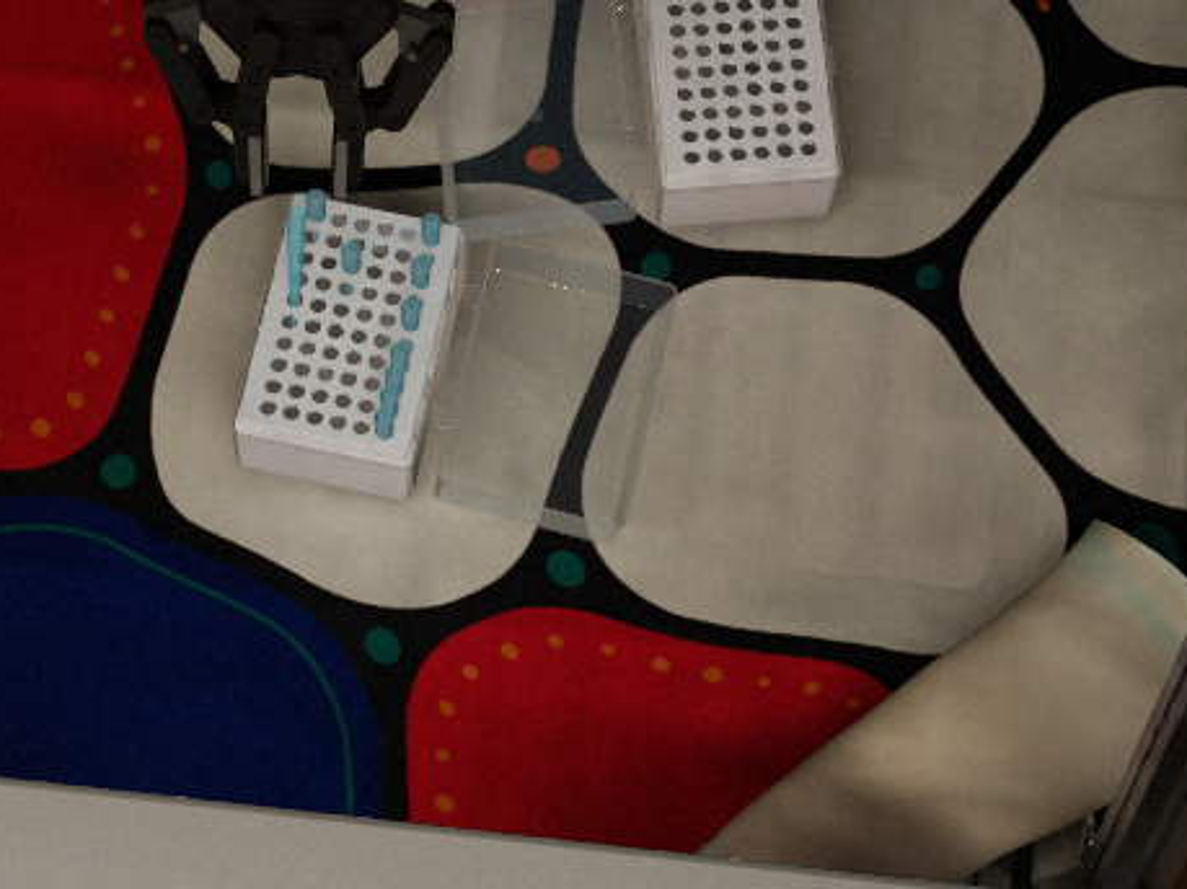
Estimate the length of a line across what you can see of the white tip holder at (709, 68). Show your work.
Actual size ≈ 18.6 cm
Edges: (427, 108), (832, 78)
Apparent size = √((832 - 427)² + (108 - 78)²) = 406 px
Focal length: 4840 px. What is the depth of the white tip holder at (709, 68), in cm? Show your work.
Depth = focal length · actual size / apparent size = 4840 · 18.6 / 406 = 221.7 cm
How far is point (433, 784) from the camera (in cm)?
214.2
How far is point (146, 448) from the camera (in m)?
2.203
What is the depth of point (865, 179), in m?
2.245
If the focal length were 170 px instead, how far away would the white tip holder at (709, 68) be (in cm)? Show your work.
Depth = focal length · actual size / apparent size = 170 · 18.6 / 406 = 7.8 cm
